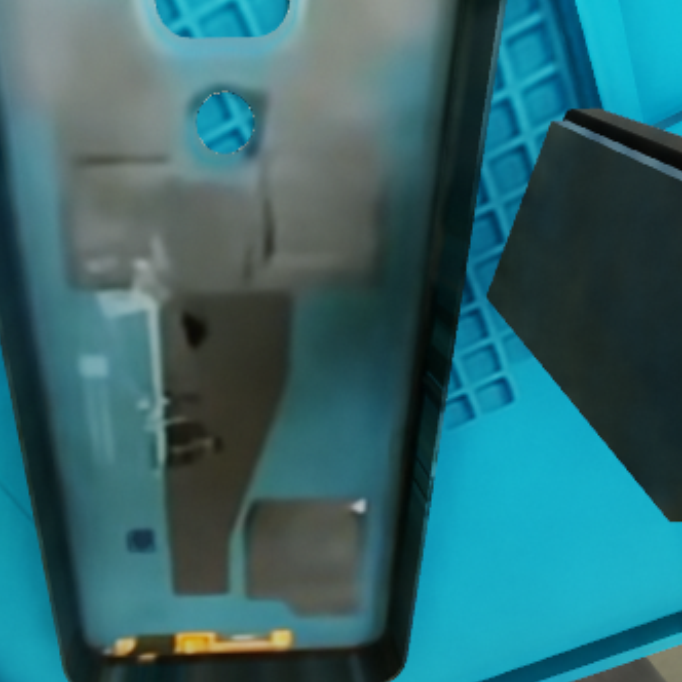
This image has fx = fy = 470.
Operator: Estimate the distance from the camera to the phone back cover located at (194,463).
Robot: around 9.3 cm
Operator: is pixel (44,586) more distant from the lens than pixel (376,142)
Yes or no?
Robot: yes
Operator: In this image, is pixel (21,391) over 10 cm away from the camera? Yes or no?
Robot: no
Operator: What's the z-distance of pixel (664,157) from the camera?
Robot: around 5.6 cm
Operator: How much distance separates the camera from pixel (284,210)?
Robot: around 7.6 cm
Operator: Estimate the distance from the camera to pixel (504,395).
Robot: around 10.5 cm
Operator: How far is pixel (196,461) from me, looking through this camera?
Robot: around 9.3 cm
